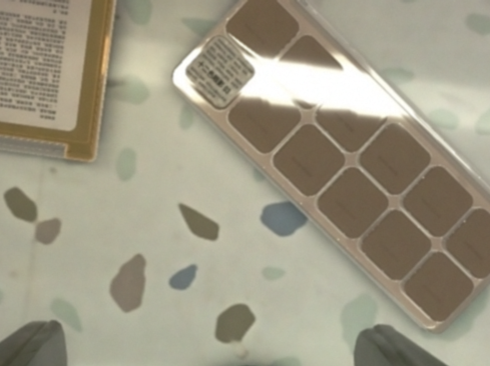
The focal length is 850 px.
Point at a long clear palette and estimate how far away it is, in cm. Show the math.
Pixel: (269, 77)
Edges: (218, 21), (489, 283)
Apparent span = √((489 - 218)² + (283 - 21)²) = 377 px
True span ≈ 12.9 cm
Distance = focal length · true span / apparent span = 850 · 12.9 / 377 = 29.1 cm
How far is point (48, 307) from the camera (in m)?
0.30
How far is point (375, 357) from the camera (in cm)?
13.7
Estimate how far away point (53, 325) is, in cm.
14.4
